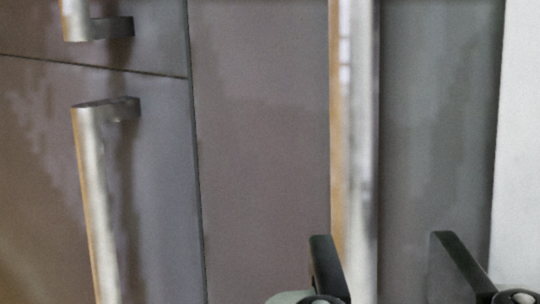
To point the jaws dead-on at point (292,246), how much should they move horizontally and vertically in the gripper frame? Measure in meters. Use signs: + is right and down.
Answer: (-0.020, 0.026)
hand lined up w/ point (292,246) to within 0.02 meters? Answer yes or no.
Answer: no
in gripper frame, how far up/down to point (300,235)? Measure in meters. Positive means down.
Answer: 0.020
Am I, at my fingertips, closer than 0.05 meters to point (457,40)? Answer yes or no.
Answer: no
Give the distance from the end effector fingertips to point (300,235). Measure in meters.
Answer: 0.071
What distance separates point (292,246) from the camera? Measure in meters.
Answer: 0.241
